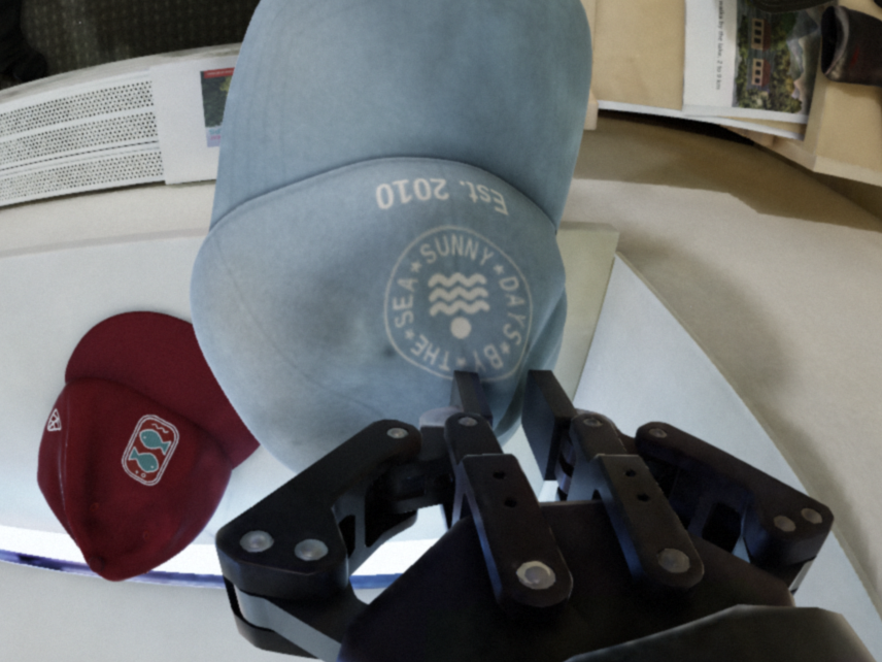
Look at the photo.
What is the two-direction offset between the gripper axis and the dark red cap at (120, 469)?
You'd move 26.2 cm left and 14.0 cm down.
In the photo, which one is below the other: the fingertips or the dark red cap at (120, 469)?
In the photo, the dark red cap at (120, 469) is below the fingertips.
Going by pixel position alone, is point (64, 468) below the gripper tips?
Yes.
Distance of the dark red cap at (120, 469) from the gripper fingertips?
That's about 32.7 cm.
